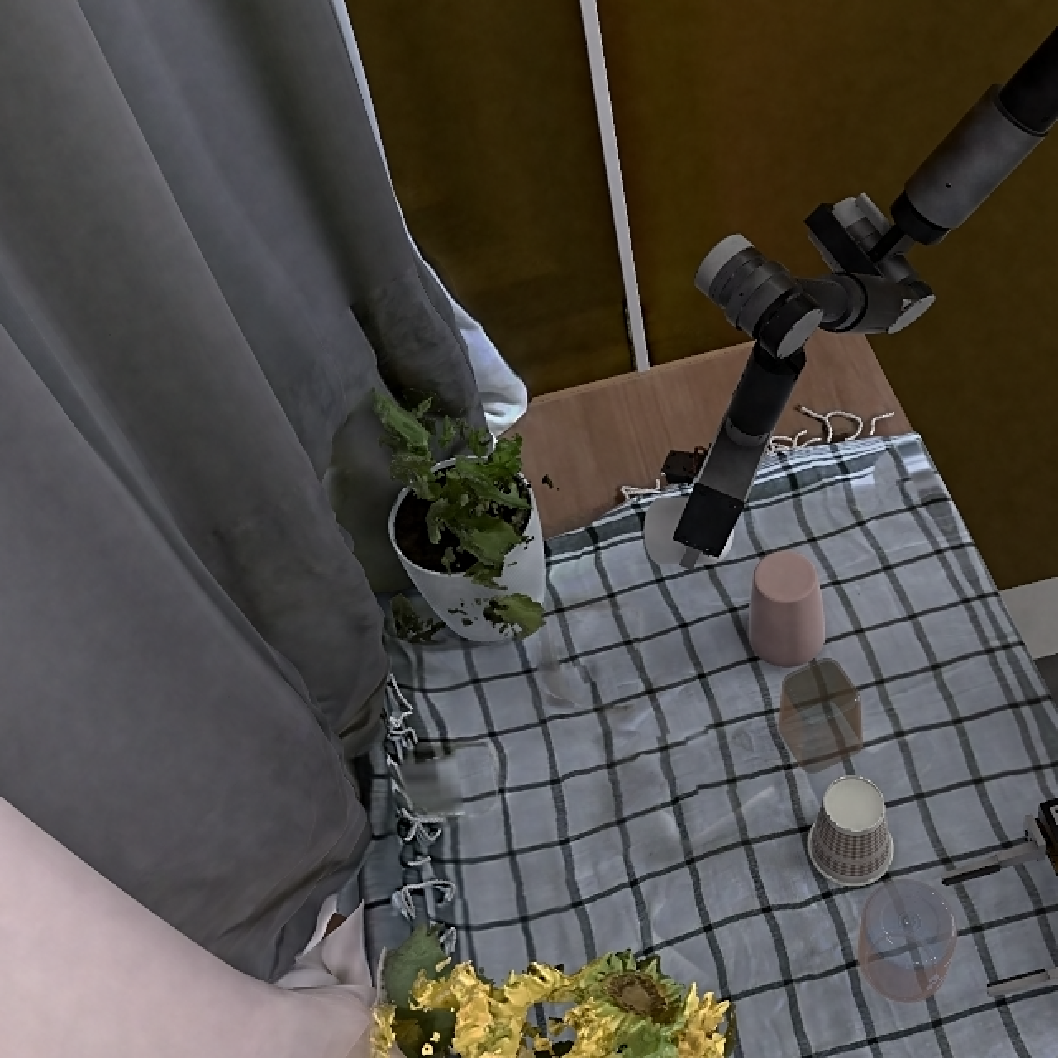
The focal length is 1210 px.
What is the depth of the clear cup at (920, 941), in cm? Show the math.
Physical size ≈ 7.5 cm
Endpoints: (858, 941), (957, 941)
Size in the image = 957 − 858 = 99 px
Distance from the camera = focal length × physical size / size in the image = 1210 × 7.5 / 99 = 91.7 cm
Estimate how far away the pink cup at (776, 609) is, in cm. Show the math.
Physical size ≈ 6.9 cm
Endpoints: (749, 609), (822, 609)
Size in the image = 822 − 749 = 73 px
Distance from the camera = focal length × physical size / size in the image = 1210 × 6.9 / 73 = 114.4 cm
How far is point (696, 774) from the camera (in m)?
1.149
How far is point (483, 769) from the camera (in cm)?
118.9
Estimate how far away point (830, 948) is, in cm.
103.5
